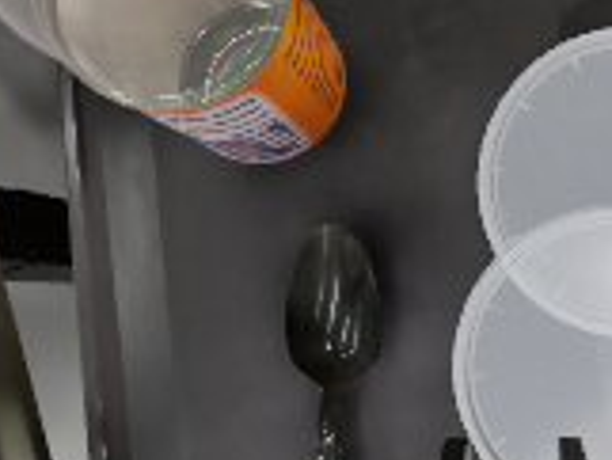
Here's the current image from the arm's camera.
Distance of the metal spoon located at <325, 302> from the lens (cm)? 22.2 centimeters.
What's the depth of point <119, 427> in this frame (cm)? 24.6 centimeters.
How much deeper does point <24, 328> sit in the image than point <423, 397> (cm)? 103.4 centimeters.
Depth to point <233, 363>, please. Report lengths in cm. 23.7 centimeters.
